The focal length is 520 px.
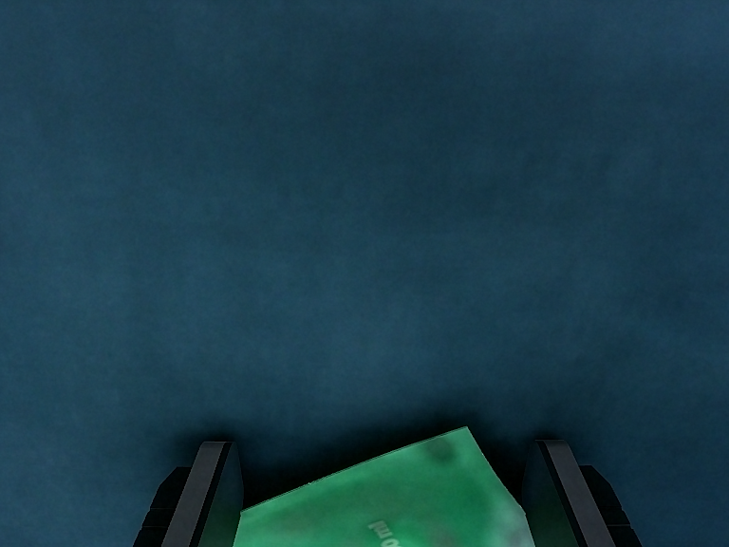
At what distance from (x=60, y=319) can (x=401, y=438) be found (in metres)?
0.076

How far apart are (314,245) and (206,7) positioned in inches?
1.65

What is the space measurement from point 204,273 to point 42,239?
3.0 centimetres

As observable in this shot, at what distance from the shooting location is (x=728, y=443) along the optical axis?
0.394ft

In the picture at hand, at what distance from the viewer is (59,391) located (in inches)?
4.42

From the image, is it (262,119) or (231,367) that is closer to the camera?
(262,119)

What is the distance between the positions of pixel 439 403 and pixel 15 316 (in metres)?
0.089

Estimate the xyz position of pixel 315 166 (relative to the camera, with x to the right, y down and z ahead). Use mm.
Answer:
(-8, -18, 89)

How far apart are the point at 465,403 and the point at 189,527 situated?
0.198 ft

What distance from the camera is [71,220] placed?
94 mm

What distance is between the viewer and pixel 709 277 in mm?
100

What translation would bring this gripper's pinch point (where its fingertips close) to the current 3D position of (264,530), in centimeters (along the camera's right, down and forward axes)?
(-2.8, 1.6, 0.2)

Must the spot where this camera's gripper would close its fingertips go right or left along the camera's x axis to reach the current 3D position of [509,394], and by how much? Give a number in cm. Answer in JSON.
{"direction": "right", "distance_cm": 2.7}

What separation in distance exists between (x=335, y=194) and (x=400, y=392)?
4.7 cm

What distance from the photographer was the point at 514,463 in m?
0.123

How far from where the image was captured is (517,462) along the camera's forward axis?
123 millimetres

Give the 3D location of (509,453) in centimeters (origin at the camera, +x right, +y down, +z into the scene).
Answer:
(3.4, 4.2, 12.1)

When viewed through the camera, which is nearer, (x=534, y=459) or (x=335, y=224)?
(x=335, y=224)

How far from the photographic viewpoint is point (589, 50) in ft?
0.265

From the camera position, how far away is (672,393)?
0.371 feet

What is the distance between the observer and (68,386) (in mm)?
112

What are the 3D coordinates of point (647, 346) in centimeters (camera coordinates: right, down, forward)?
(5.8, 1.5, 10.7)

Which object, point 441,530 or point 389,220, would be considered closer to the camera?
point 389,220

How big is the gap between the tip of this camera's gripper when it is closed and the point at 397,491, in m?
0.007
